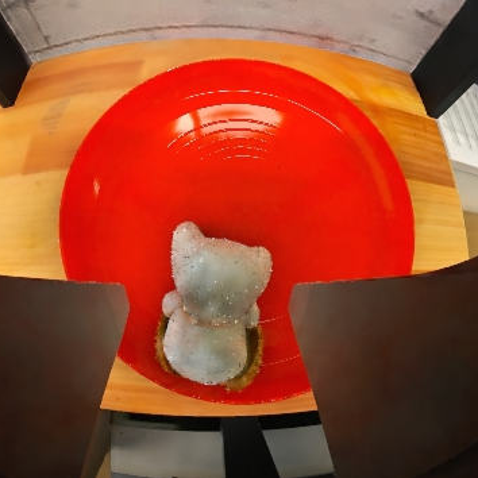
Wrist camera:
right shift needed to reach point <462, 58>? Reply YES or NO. YES.
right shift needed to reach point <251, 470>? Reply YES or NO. YES.
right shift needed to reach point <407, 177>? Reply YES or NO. YES.
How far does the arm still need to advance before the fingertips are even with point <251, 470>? About 0.02m along the axis.
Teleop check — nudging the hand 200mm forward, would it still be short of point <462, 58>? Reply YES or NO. NO.
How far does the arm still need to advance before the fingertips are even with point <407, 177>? About 0.08m, forward only.
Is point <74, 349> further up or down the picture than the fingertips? Point <74, 349> is further down in the picture.
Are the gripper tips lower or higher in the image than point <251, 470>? In the image, the gripper tips appear higher than point <251, 470>.
